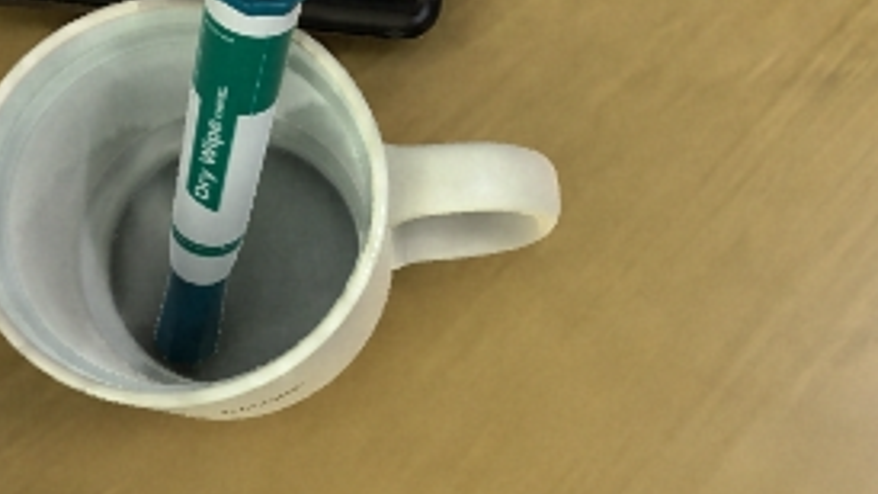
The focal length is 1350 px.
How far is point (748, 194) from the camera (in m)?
0.411
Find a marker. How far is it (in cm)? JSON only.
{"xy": [206, 190], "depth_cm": 30.4}
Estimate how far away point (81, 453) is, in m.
0.379
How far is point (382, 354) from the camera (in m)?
0.392
